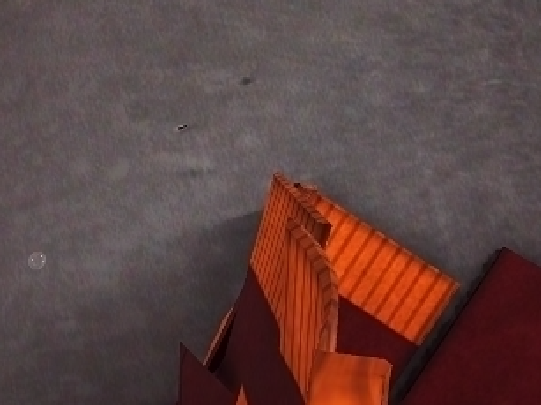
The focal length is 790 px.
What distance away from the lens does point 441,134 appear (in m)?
0.375

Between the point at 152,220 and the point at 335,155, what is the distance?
9.7 cm

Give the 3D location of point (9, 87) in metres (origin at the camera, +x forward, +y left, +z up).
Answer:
(0.433, 0.137, 0.061)

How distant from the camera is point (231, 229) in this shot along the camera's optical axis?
0.389 meters

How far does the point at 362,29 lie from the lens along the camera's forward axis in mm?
396

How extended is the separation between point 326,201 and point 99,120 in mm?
137

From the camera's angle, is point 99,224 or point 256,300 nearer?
point 256,300

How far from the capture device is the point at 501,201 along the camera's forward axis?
1.188 ft

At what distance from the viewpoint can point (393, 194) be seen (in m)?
0.374

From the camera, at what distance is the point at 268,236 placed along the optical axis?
0.252 meters

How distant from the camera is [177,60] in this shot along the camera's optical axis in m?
0.415

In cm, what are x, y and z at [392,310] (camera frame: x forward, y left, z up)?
(34.3, -5.3, -4.8)

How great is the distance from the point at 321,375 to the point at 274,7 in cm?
32.3

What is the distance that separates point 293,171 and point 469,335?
0.380ft

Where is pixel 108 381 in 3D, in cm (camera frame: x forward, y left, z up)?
(38.7, 7.8, -8.7)

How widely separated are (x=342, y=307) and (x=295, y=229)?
0.175 metres

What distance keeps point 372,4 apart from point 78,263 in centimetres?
19.6

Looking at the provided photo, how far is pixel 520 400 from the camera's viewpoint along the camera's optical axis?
332mm

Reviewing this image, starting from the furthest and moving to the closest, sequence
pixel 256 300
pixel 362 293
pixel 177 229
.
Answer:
1. pixel 177 229
2. pixel 362 293
3. pixel 256 300

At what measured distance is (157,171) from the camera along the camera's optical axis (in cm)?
40.4

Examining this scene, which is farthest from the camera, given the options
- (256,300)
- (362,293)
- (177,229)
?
(177,229)

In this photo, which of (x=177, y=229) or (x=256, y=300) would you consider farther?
(x=177, y=229)
